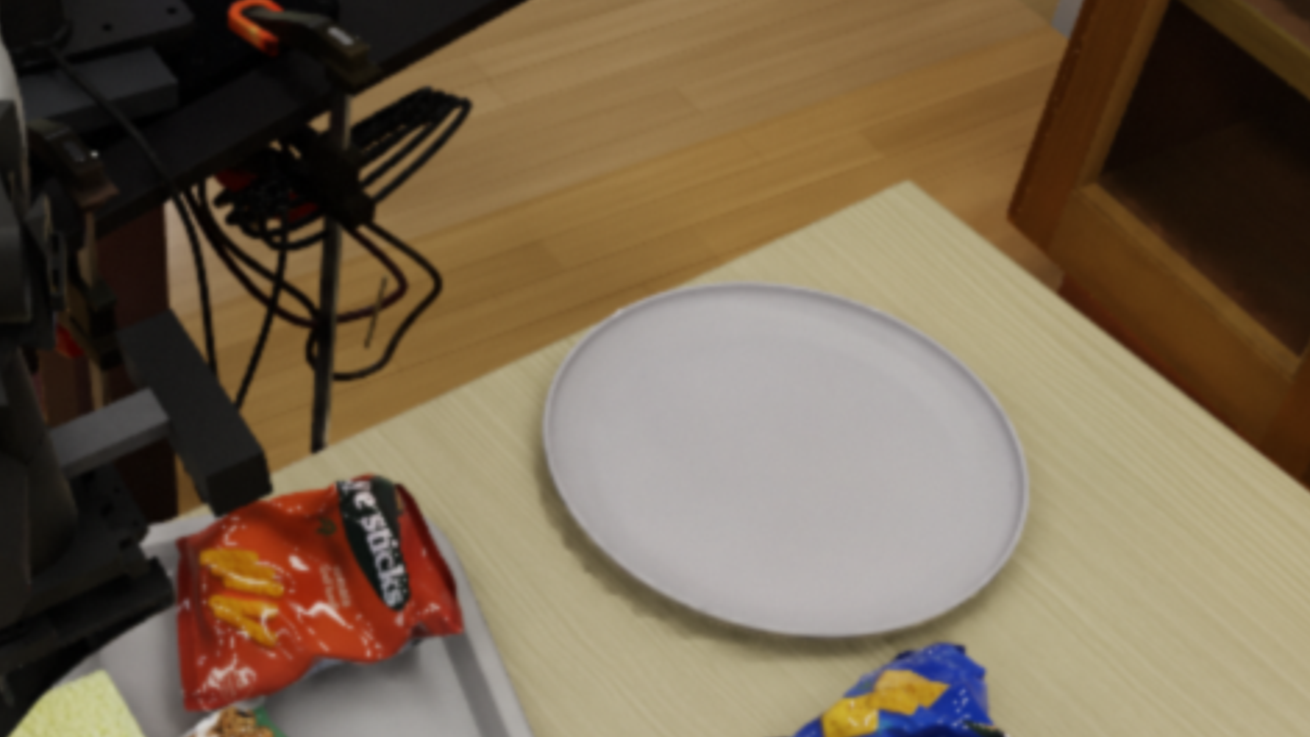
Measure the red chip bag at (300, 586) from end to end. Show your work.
Actual span ≈ 13.1 cm
Edge pixels: (178, 624), (436, 545)
Span in pixels = √((436 - 178)² + (624 - 545)²) = 270 px
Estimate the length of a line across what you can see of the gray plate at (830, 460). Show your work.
Actual span ≈ 26.8 cm
Edge pixels: (545, 402), (1026, 522)
Span in pixels = √((1026 - 545)² + (522 - 402)²) = 496 px
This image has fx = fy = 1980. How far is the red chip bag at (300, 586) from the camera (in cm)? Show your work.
Depth = focal length × actual span / span in pixels = 1980 × 13.1 / 270 = 96.1 cm
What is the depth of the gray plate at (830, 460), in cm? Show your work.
Depth = focal length × actual span / span in pixels = 1980 × 26.8 / 496 = 107.0 cm
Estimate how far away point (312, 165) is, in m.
1.194
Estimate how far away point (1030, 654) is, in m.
1.024
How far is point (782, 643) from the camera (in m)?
1.017
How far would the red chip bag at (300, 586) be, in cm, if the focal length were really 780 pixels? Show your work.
Depth = focal length × actual span / span in pixels = 780 × 13.1 / 270 = 37.8 cm
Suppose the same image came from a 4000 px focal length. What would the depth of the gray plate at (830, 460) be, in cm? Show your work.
Depth = focal length × actual span / span in pixels = 4000 × 26.8 / 496 = 216.1 cm
